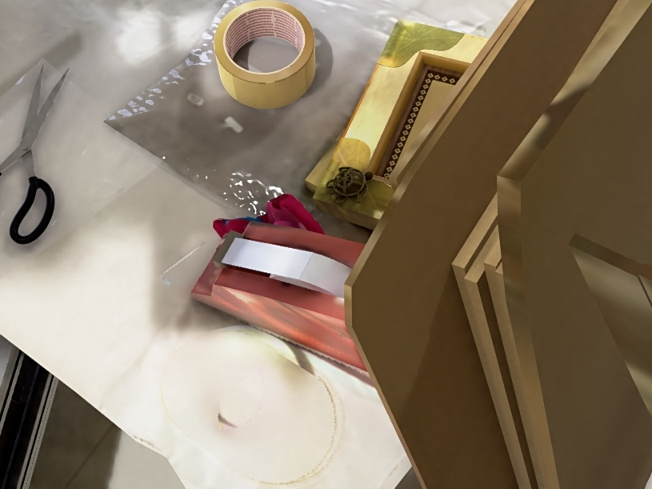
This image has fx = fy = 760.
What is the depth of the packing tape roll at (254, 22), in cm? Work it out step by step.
True span ≈ 10.8 cm
Edges: (264, 0), (264, 108)
Span in the image = 108 − 0 = 108 px
Depth = focal length × true span / span in the image = 760 × 10.8 / 108 = 76.0 cm
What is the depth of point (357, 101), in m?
0.755
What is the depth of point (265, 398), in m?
0.640
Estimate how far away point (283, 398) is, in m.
0.639
